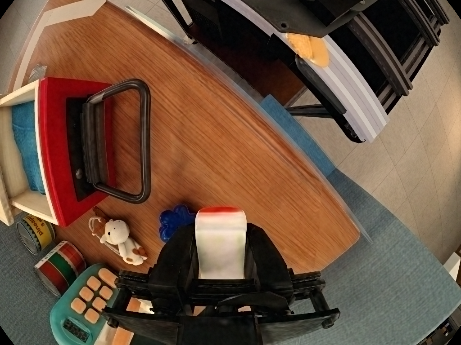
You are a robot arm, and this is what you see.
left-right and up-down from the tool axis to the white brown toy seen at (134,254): left by 10.8 cm, down by 7.8 cm
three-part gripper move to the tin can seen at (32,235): left by 29.6 cm, down by 6.9 cm, forward by 2.9 cm
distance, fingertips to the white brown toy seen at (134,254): 14.4 cm
